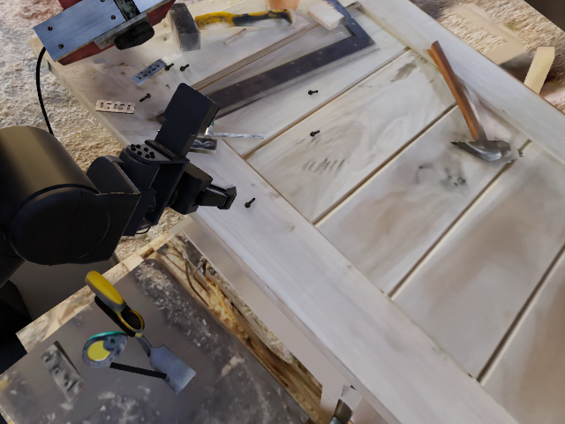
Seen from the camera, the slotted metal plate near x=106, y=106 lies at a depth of 0.756 m.
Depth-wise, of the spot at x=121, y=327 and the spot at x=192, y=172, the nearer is the spot at x=192, y=172.
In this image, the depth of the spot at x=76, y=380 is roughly 0.666 m.
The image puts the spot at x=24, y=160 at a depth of 0.327 m.
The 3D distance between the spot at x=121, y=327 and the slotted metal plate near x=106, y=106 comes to 0.408 m.
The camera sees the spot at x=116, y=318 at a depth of 0.718 m.
